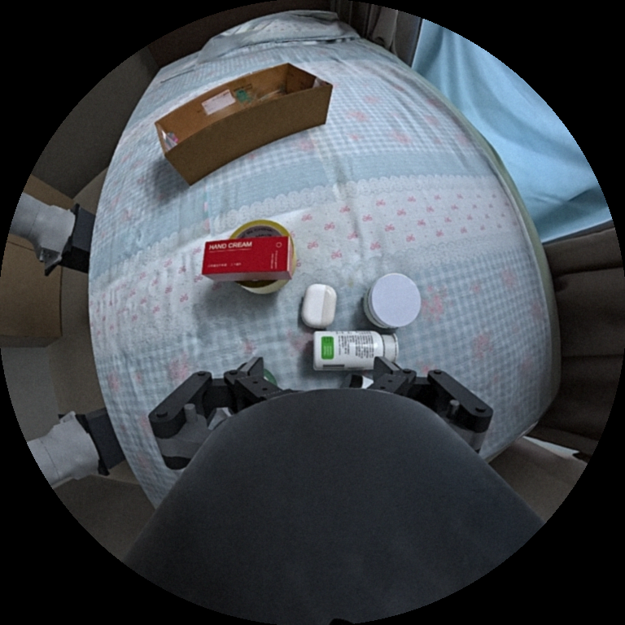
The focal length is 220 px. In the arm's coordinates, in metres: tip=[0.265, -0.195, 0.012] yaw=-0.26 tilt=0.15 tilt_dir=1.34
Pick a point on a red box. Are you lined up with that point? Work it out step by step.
Red box: pixel (251, 256)
Going straight down, the gripper lands at: (317, 356)
Error right in the image ≈ -0.070 m
Error up in the image ≈ 0.105 m
Image right, in the arm's axes = (cos(yaw), sin(yaw)) = (cos(-0.26), sin(-0.26)) = (0.966, -0.257)
Image up, in the arm's axes = (-sin(yaw), cos(yaw)) = (0.257, 0.966)
Move = error right × image right + error up × image up = -0.070 × (0.966, -0.257) + 0.105 × (0.257, 0.966) = (-0.041, 0.119) m
Target = tip + move = (0.265, -0.195) + (-0.041, 0.119) = (0.224, -0.076) m
Length of the move = √((-0.041)² + 0.119²) = 0.126 m
Lined up (within 0.02 m)? 0.126 ≥ 0.02, so no
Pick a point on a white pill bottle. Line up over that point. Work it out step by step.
White pill bottle: pixel (360, 355)
Going straight down, the gripper lands at: (317, 356)
Error right in the image ≈ 0.049 m
Error up in the image ≈ 0.000 m
Image right, in the arm's axes = (cos(yaw), sin(yaw)) = (cos(-0.26), sin(-0.26)) = (0.966, -0.257)
Image up, in the arm's axes = (-sin(yaw), cos(yaw)) = (0.257, 0.966)
Move = error right × image right + error up × image up = 0.049 × (0.966, -0.257) + 0.000 × (0.257, 0.966) = (0.047, -0.013) m
Target = tip + move = (0.265, -0.195) + (0.047, -0.013) = (0.312, -0.208) m
Length of the move = √(0.047² + (-0.013)²) = 0.049 m
Lined up before the move (within 0.02 m)? 0.049 ≥ 0.02, so no
